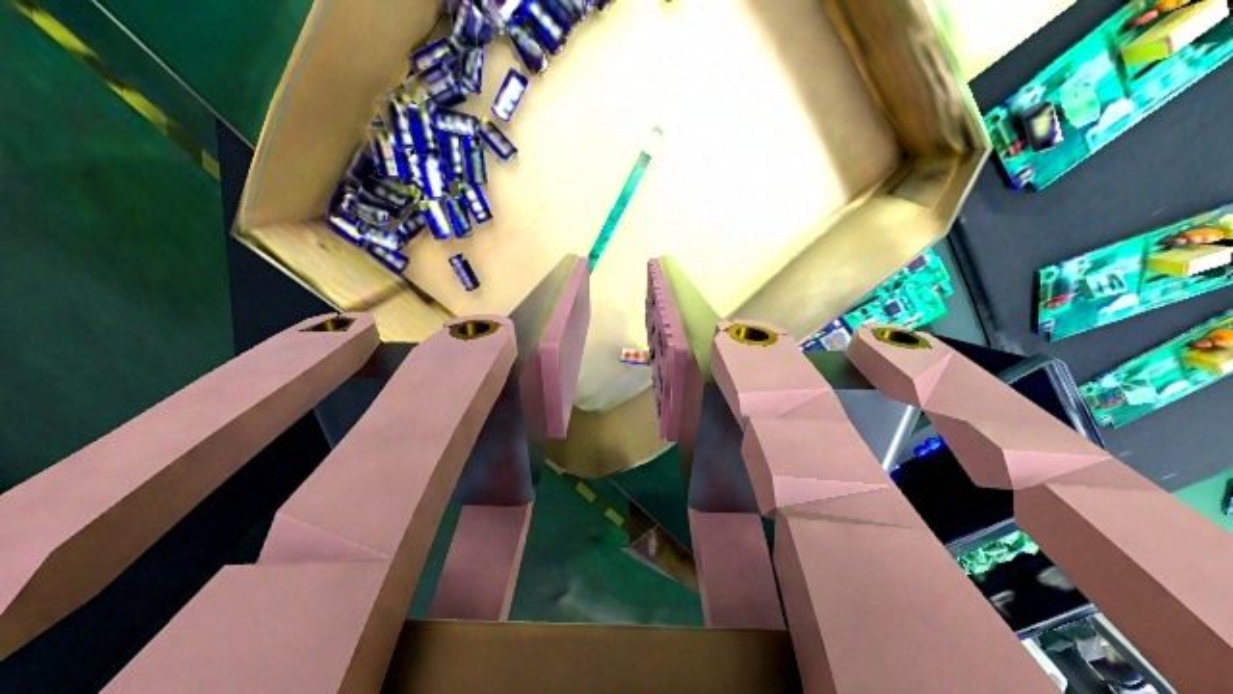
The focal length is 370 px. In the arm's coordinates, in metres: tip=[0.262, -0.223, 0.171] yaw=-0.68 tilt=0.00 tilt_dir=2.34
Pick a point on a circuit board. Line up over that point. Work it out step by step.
Circuit board: pixel (1191, 265)
Where the gripper would land: (620, 237)
Offset right in the image ≈ 0.258 m
Offset up in the image ≈ -0.006 m
Image right, in the arm's axes = (cos(yaw), sin(yaw)) = (cos(-0.68), sin(-0.68)) = (0.778, -0.629)
Image up, in the arm's axes = (-sin(yaw), cos(yaw)) = (0.629, 0.778)
Move = offset right × image right + offset up × image up = 0.258 × (0.778, -0.629) + (-0.006) × (0.629, 0.778) = (0.197, -0.167) m
Goal = tip + move = (0.262, -0.223) + (0.197, -0.167) = (0.459, -0.390) m
Length of the move = √(0.197² + (-0.167)²) = 0.258 m
Already lined up (within 0.02 m)? 0.258 ≥ 0.02, so no
